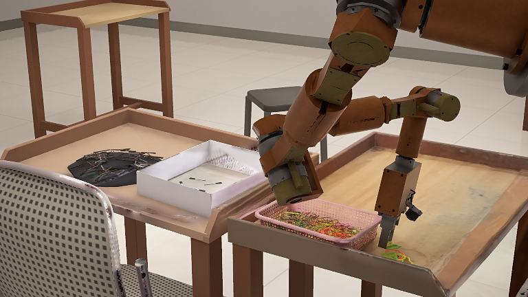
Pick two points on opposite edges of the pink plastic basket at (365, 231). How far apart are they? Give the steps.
Actual size ~ 23.5 cm
Edges: (266, 205), (375, 234)
Size in pixels = sqrt((375 - 266)**2 + (234 - 205)**2) = 113 px
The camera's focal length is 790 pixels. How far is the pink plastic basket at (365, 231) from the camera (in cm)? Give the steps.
Depth = focal length * actual size / size in pixels = 790 * 23.5 / 113 = 164.3 cm
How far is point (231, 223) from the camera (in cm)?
162.7
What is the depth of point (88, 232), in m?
1.42
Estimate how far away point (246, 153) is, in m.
1.97
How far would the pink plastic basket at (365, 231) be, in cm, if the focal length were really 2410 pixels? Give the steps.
Depth = focal length * actual size / size in pixels = 2410 * 23.5 / 113 = 501.2 cm
